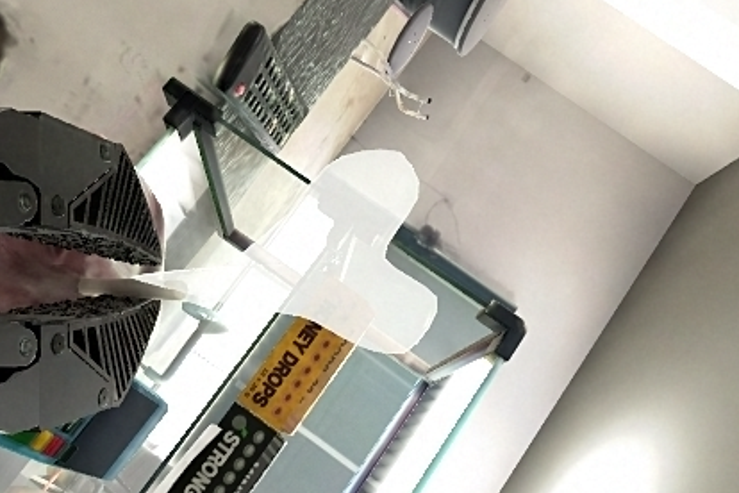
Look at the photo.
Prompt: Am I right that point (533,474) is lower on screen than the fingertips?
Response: yes

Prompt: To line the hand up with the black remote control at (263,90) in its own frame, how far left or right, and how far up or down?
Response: 1.0 cm to the left / 12.8 cm up

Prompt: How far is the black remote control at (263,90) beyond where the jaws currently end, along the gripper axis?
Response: 20.3 cm

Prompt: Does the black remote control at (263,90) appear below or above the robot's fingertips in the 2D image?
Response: above

